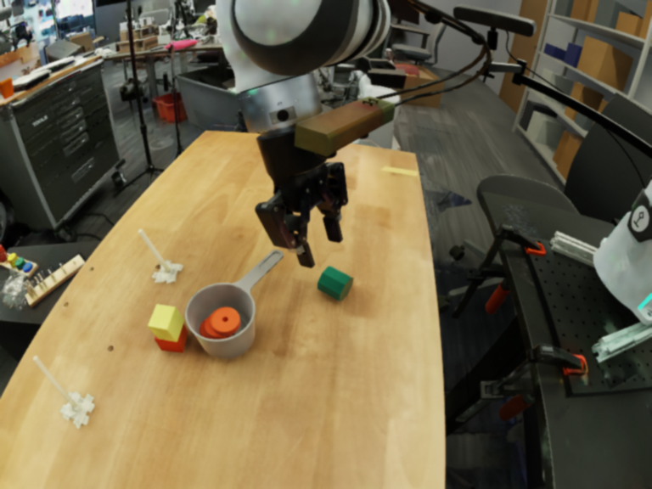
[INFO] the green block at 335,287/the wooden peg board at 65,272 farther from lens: wooden peg board
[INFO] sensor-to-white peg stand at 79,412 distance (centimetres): 29.6
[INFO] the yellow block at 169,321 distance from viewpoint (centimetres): 35.5
